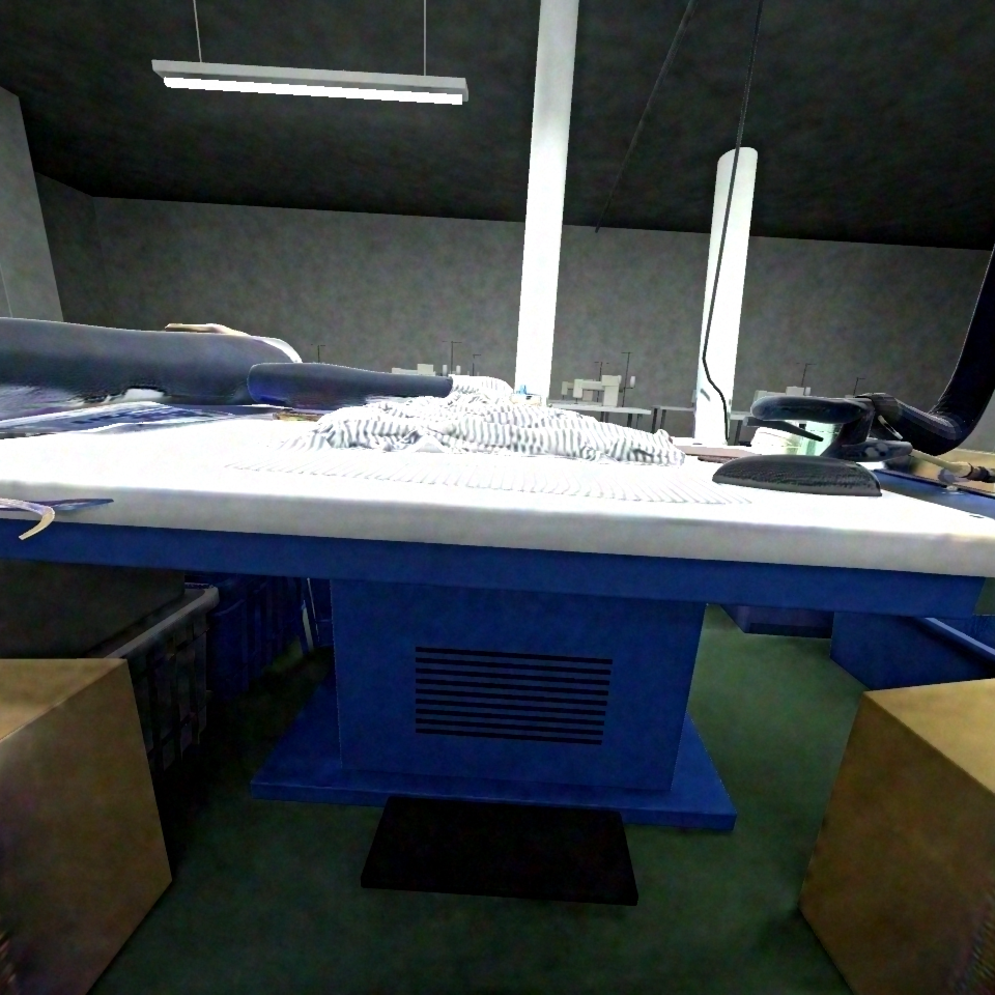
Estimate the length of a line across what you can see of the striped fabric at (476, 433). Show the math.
Real size ≈ 61.0 cm
Endpoints: (315, 425), (672, 444)
Size in pixels = √((672 - 315)² + (444 - 425)²) = 358 px
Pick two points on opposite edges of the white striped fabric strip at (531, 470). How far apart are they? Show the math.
Real size ≈ 61.8 cm
Endpoints: (272, 450), (720, 485)
Size in pixels = √((720 - 272)² + (485 - 450)²) = 449 px
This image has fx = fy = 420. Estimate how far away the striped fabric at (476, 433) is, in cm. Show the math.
Distance from the camera = focal length · real size / size in pixels = 420 · 61.0 / 358 = 71.6 cm
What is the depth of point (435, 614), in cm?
83.4
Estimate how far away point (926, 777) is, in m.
0.575
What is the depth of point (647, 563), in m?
0.455
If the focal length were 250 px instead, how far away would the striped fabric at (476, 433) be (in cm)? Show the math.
Distance from the camera = focal length · real size / size in pixels = 250 · 61.0 / 358 = 42.6 cm
